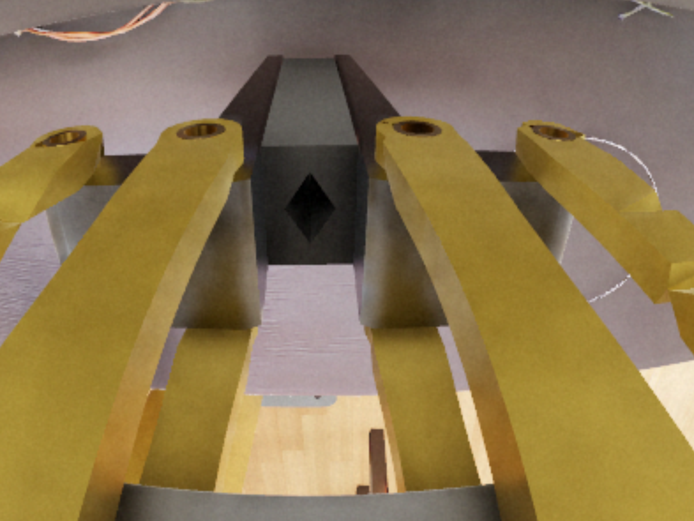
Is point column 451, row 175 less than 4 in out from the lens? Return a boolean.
True

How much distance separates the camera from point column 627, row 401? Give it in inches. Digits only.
0.9

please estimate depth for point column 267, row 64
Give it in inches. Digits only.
4.4

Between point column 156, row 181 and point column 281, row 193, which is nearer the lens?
point column 156, row 181

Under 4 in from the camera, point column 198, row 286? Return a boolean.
True

